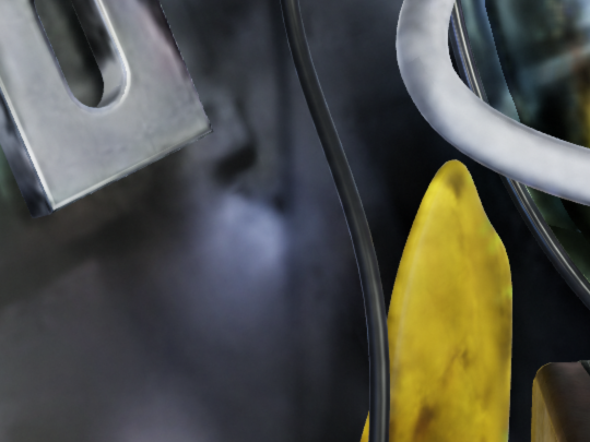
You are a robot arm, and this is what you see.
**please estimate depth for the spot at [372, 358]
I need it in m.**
0.172

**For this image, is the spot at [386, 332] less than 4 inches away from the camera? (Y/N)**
N

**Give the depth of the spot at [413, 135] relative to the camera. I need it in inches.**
7.9

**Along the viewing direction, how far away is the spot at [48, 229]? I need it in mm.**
172

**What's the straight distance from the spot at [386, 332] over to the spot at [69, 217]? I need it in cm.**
3.9

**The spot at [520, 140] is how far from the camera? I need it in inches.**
4.9

